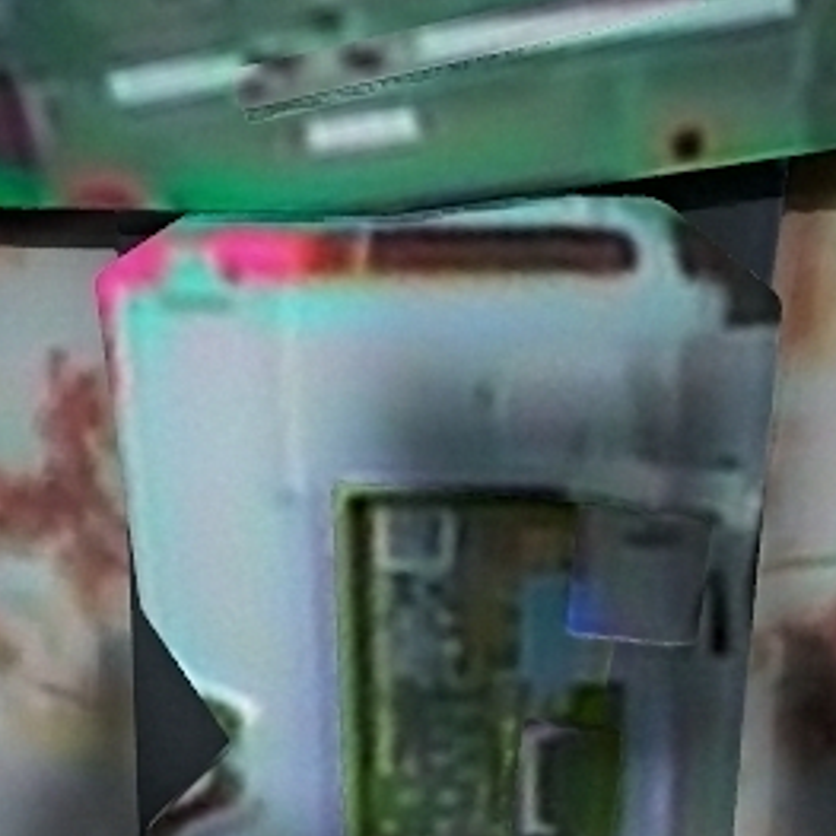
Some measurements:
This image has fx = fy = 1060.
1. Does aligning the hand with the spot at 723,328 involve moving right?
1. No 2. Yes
2
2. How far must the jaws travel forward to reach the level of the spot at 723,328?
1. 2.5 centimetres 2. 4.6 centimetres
1
